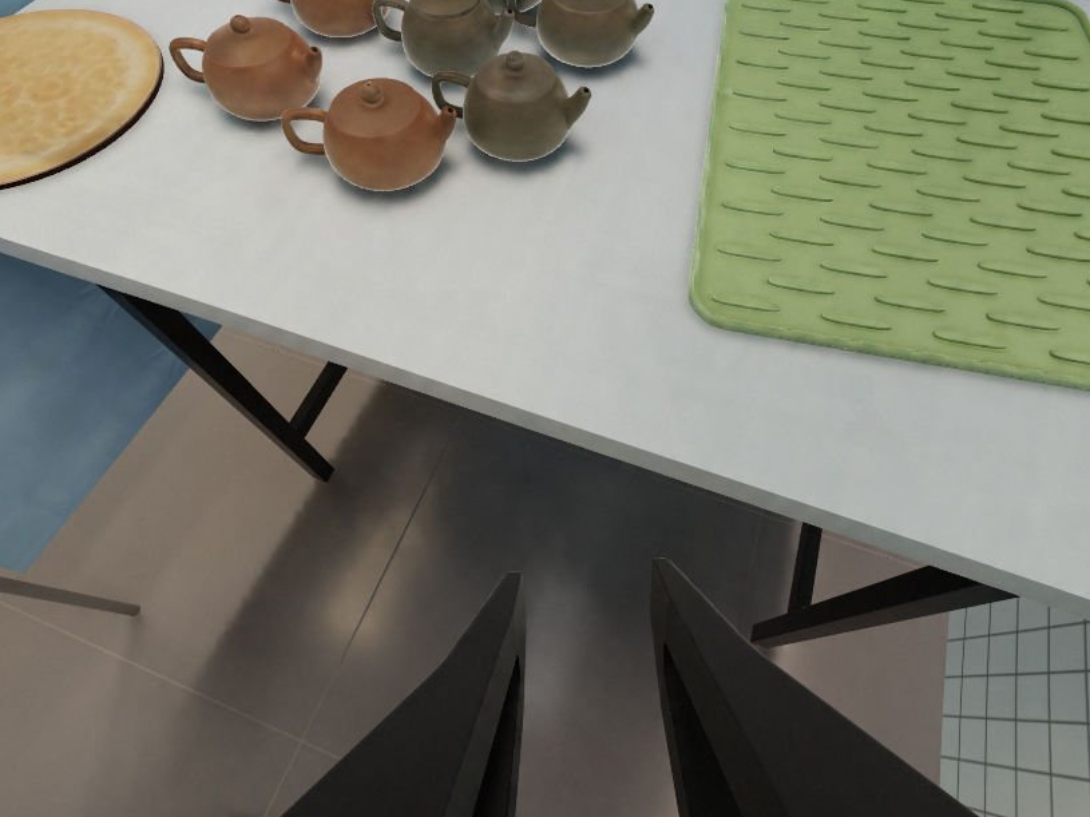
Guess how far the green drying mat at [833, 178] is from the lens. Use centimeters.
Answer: 39.4 cm
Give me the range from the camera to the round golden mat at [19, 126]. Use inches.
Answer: 16.5 in
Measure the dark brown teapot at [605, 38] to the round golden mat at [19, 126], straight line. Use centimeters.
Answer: 43.7 cm
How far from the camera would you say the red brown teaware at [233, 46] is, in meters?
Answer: 0.391 m
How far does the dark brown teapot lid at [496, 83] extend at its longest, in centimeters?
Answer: 5.3 cm
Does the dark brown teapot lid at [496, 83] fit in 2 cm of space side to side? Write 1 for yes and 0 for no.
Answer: 0
